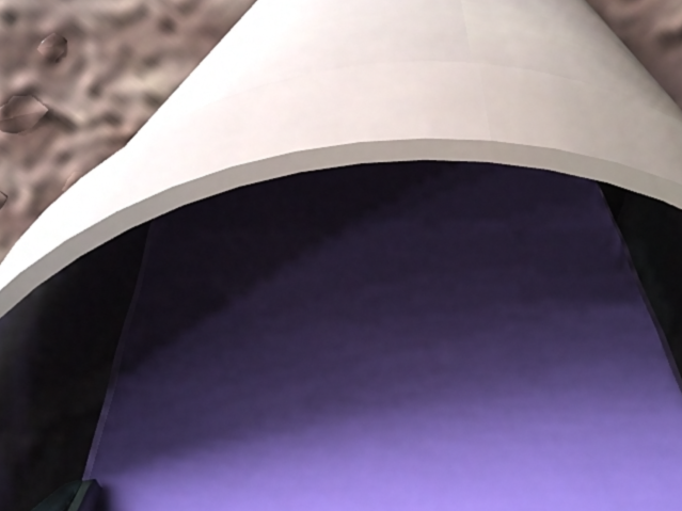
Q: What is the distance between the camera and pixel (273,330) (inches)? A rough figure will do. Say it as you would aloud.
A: Five inches.
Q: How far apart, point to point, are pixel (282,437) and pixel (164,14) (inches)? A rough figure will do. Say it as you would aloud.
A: Four inches.
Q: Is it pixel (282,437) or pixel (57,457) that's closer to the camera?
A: Pixel (282,437).
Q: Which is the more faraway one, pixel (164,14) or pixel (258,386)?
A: Pixel (164,14).
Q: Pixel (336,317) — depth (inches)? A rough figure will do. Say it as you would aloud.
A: Five inches.
